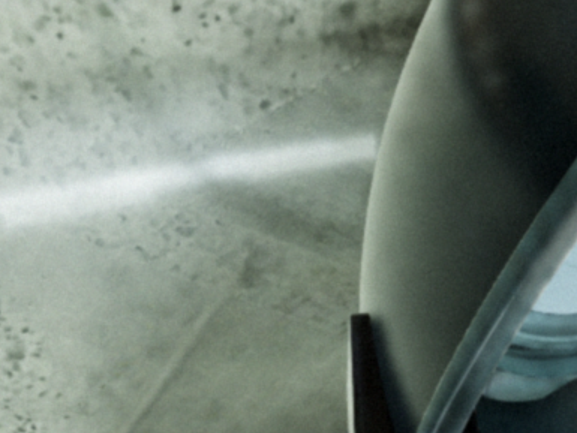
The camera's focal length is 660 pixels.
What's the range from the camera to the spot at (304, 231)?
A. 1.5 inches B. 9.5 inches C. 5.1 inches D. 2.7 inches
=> B
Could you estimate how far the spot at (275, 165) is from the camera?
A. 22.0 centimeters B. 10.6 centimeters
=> A
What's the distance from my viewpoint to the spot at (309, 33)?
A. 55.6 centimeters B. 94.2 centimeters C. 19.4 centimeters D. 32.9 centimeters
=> C
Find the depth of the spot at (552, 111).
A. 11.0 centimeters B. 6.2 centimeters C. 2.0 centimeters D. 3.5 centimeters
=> B
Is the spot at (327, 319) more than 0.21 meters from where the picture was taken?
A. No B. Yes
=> B
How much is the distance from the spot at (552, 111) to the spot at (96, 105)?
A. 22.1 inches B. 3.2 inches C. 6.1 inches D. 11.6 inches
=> C
